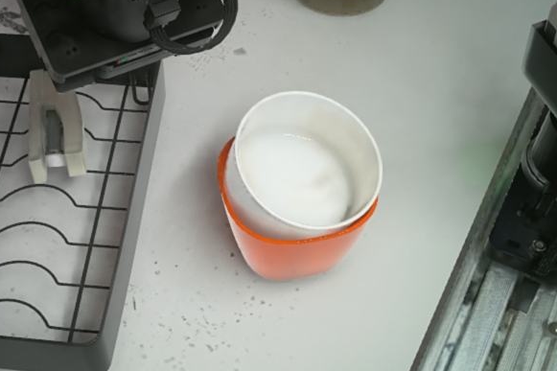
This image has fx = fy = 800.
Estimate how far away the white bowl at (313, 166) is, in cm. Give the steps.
True size ≈ 11.1 cm
Edge pixels: (224, 165), (382, 165)
Size in pixels = 382 - 224 = 158 px
Distance = focal length × true size / size in pixels = 800 × 11.1 / 158 = 56.2 cm
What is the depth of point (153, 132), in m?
0.648
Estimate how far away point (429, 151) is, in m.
0.685
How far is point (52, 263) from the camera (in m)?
0.629
